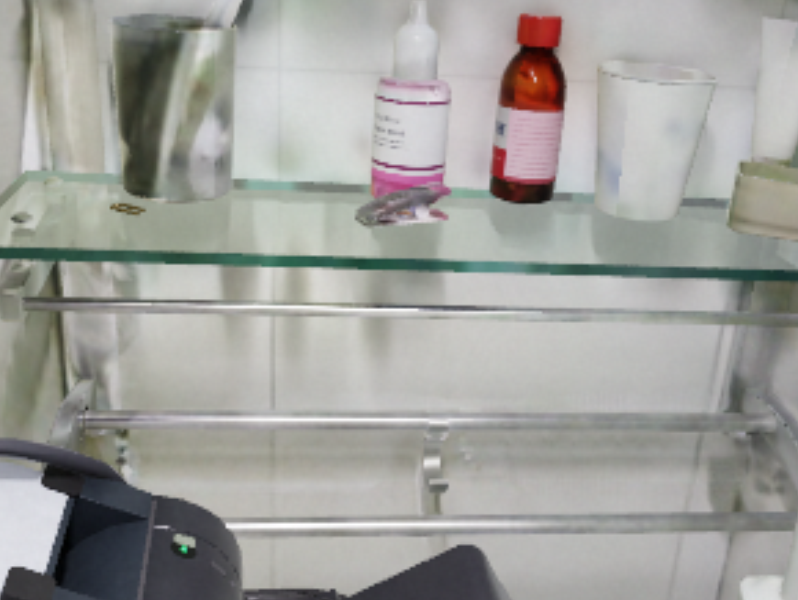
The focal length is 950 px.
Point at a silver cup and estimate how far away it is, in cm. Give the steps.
Location: (171, 103)
Edges: (115, 108), (233, 108)
Size in the image = 233 - 115 = 118 px
Physical size ≈ 6.0 cm
Depth = focal length × physical size / size in the image = 950 × 6.0 / 118 = 48.3 cm
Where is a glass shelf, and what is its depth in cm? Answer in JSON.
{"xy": [548, 240], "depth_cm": 49.9}
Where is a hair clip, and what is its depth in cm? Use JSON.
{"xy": [400, 199], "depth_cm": 49.9}
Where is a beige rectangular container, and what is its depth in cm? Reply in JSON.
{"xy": [780, 207], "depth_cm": 52.3}
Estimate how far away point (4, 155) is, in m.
0.55
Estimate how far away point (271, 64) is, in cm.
55.4
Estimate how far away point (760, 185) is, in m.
0.52
